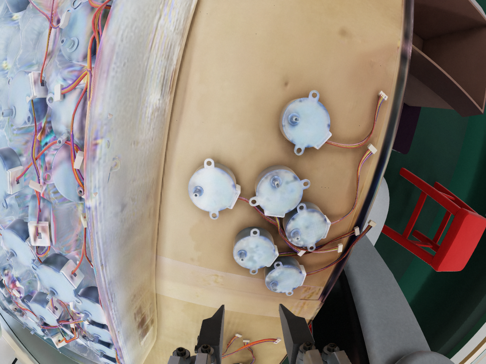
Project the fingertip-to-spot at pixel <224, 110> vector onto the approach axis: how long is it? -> The spot at pixel <224, 110>: 7 mm.
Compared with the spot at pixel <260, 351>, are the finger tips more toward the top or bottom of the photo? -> The finger tips are closer to the top edge than the spot at pixel <260, 351>.
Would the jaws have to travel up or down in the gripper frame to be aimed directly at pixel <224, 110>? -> In gripper coordinates, the vertical direction toward pixel <224, 110> is up.
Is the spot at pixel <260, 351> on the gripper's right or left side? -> Easy: right.
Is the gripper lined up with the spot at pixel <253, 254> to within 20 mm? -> no
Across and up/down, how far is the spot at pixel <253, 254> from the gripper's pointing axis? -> The gripper should go 1 mm to the right and 38 mm up.
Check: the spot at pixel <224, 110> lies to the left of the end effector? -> yes
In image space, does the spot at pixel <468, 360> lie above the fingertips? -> No.
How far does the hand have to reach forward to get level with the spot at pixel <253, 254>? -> 29 mm ahead.
